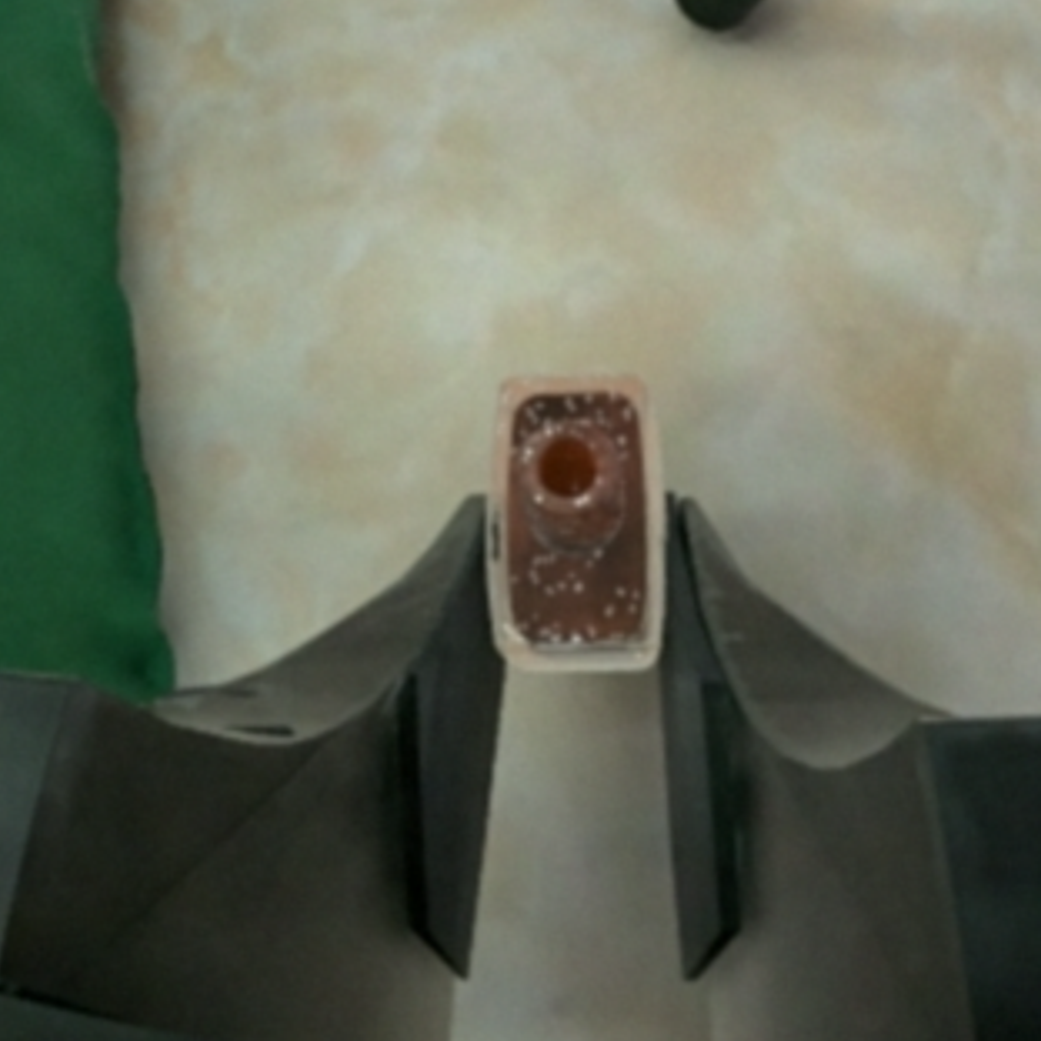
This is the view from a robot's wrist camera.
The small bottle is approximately 2.1 centimetres in width.
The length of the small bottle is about 3.7 centimetres.
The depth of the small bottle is 11.5 centimetres.
